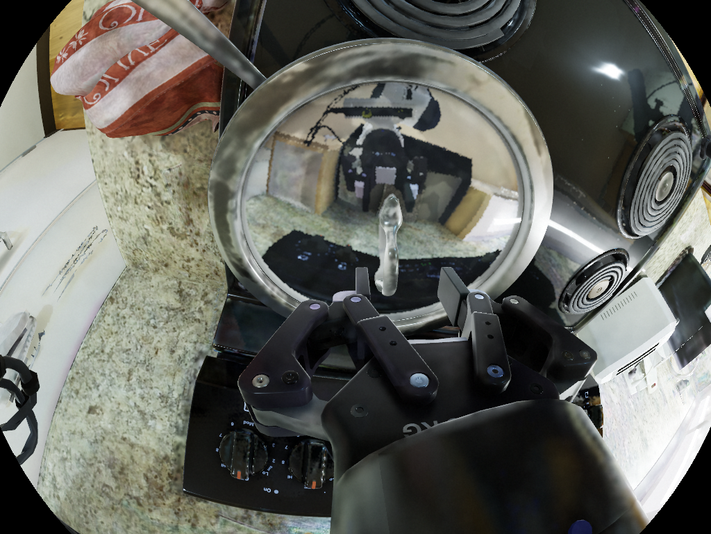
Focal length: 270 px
**Question:** To point the jaws dead-on at the burner seen at <492, 28>, how much should they move horizontally and vertically in the gripper's frame? Round it.
**Answer:** 8 centimetres to the right / 20 centimetres up

**Question:** Which ways, and how much each, should the gripper shift so its fingertips land on the surface at <181, 318>? Round it.
**Answer:** 34 centimetres to the left / 16 centimetres down / 17 centimetres forward

**Question:** Which direction and how far sideways to align the fingertips with the surface at <166, 347>? Round it.
**Answer:** 34 centimetres to the left

**Question:** sideways + vertical offset from gripper axis to the surface at <154, 387>
Round it.
**Answer:** 34 centimetres to the left / 21 centimetres down

